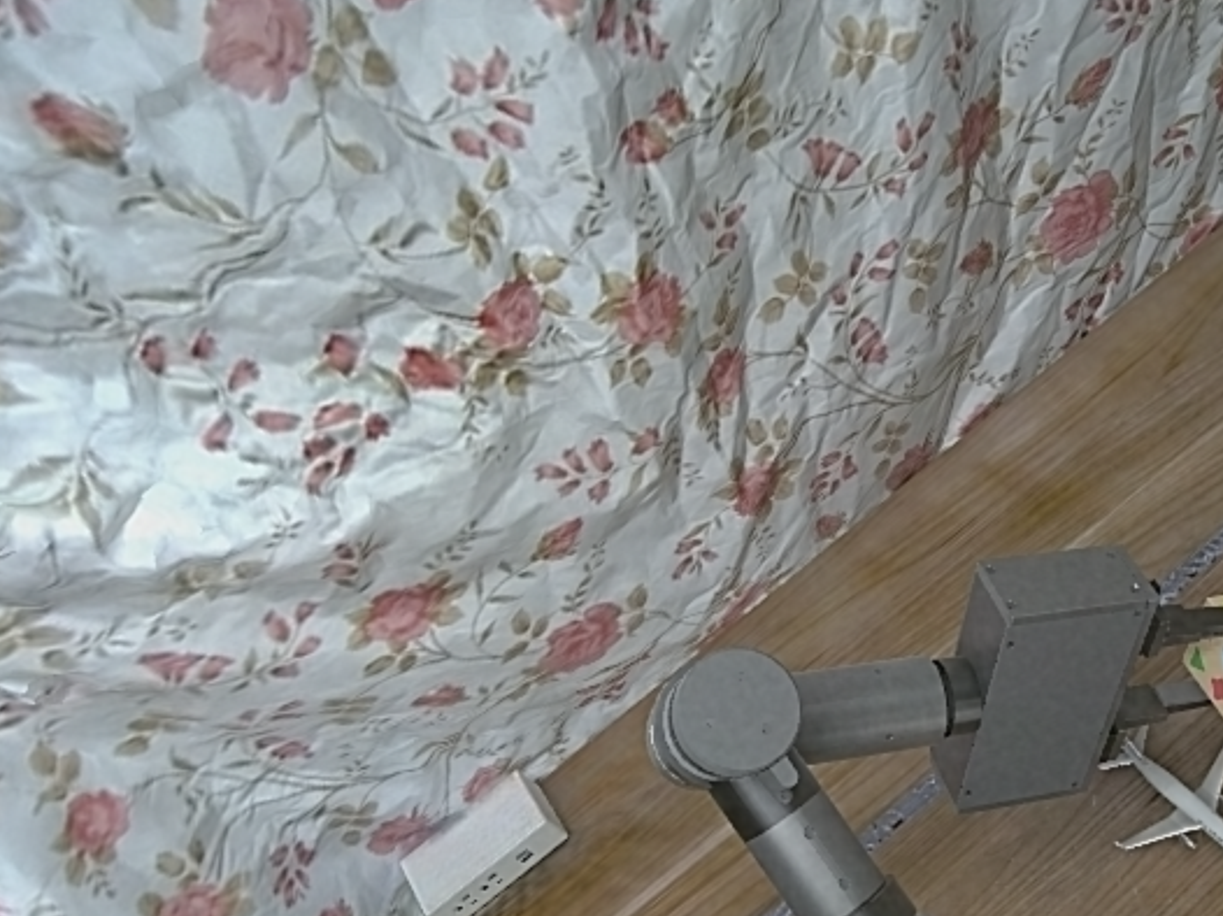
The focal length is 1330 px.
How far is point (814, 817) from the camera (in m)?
0.61
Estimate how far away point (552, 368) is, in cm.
93.0
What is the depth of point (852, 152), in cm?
101.2
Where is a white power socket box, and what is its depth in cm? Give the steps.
Location: (480, 833)
Edges: (418, 902), (547, 800)
Size in pixels = √((547 - 418)² + (902 - 800)²) = 164 px
Real size ≈ 14.6 cm
Depth = focal length · real size / size in pixels = 1330 · 14.6 / 164 = 118.4 cm
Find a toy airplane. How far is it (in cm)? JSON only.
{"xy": [1179, 824], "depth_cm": 105.6}
